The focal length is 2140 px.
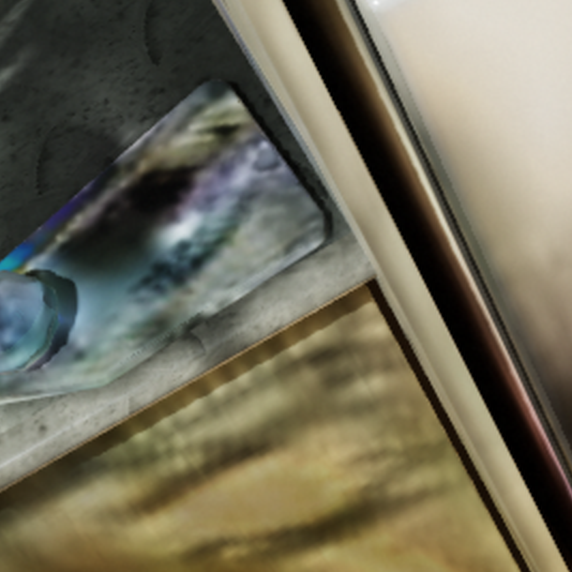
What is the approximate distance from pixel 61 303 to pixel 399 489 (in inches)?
12.73

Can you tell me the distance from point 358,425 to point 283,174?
0.692ft

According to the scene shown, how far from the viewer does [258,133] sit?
1.37 meters

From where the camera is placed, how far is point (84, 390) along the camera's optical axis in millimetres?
1317

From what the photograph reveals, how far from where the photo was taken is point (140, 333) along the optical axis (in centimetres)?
131.1

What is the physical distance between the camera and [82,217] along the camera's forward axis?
1.38 m

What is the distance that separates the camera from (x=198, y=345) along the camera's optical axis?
1310mm

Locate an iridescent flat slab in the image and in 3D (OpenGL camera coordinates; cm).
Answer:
(217,166), at (-4.4, 7.7, -136.7)

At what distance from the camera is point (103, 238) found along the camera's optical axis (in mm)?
1364

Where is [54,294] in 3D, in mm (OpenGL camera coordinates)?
(-142, -5, -1317)

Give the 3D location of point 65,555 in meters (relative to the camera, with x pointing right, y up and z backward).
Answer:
(-0.148, -0.181, -1.437)

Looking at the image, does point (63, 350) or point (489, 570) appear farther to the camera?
point (489, 570)

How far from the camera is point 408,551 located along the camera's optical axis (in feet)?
5.24

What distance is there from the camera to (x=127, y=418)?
1.32m

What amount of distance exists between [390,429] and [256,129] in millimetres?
246

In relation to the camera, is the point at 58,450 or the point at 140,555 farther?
the point at 140,555

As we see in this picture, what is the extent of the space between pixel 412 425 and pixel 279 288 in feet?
0.73

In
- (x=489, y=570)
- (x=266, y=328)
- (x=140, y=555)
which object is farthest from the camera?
(x=489, y=570)
